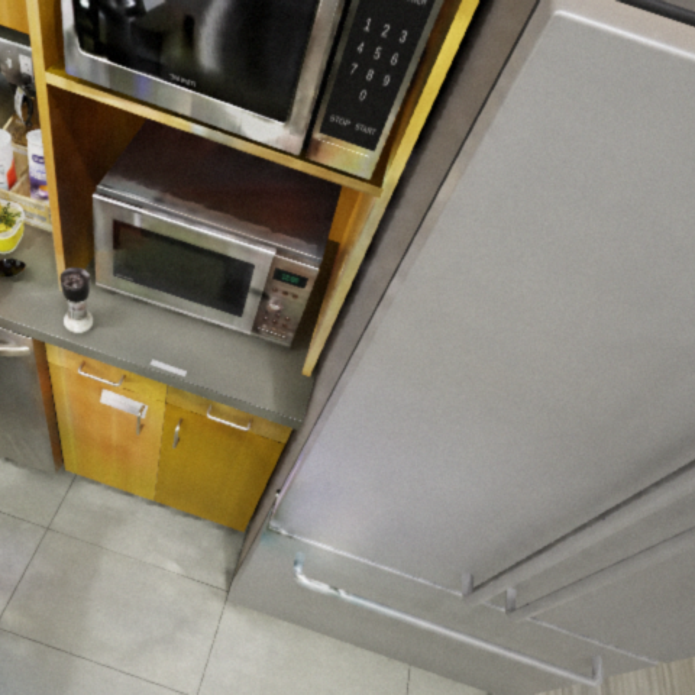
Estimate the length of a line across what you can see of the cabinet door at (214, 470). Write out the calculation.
Real size: about 29.7 cm
Endpoints: (160, 452), (264, 488)
Apparent size = sqrt((264 - 160)^2 + (488 - 452)^2) = 110 px
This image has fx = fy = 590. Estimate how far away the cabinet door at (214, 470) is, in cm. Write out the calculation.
Depth = focal length * real size / apparent size = 590 * 29.7 / 110 = 159.3 cm
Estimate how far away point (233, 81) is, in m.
0.85
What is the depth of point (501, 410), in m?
0.79
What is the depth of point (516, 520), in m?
0.99
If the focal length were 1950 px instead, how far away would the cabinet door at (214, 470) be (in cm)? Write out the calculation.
Depth = focal length * real size / apparent size = 1950 * 29.7 / 110 = 526.5 cm
